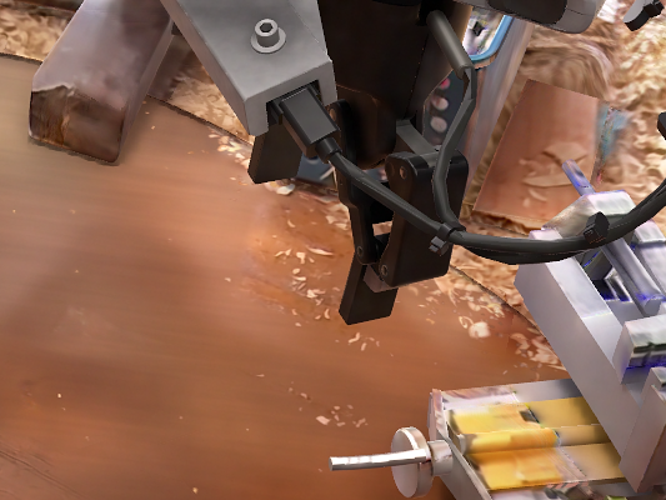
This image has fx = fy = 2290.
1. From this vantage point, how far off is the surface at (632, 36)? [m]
1.52 m
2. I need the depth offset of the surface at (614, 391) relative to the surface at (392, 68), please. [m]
0.21 m
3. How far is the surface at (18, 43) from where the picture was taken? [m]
1.37 m
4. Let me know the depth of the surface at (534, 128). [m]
1.38 m
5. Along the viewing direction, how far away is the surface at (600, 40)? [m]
1.50 m
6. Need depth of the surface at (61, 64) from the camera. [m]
1.31 m
